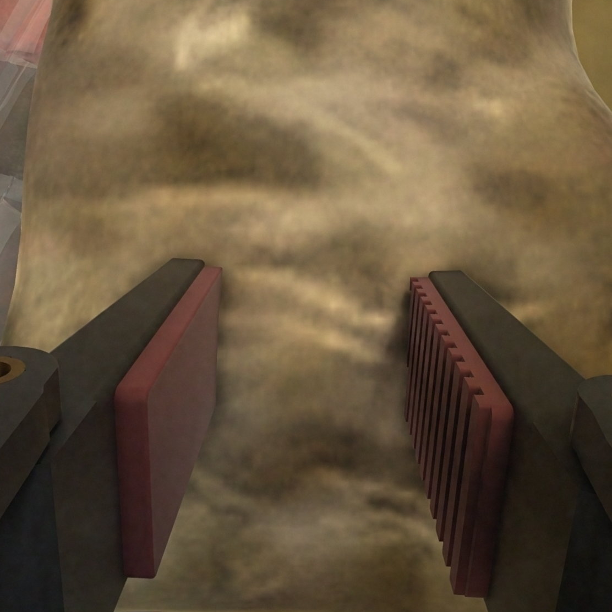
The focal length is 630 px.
**Question:** Which is more close to camera, pixel (602,88) or pixel (219,548)?
**Answer:** pixel (219,548)

**Question:** Does the gap between the lens and pixel (367,228) exceed 50 millimeters? Answer yes or no.
**Answer:** yes

**Question:** Estimate the camera's range to pixel (93,23).
**Answer:** 114 millimeters

**Question:** How far back from the lens is pixel (409,466)?
**Answer:** 103 millimeters

**Question:** What's the camera's distance to pixel (558,301)?
**Answer:** 104 millimeters

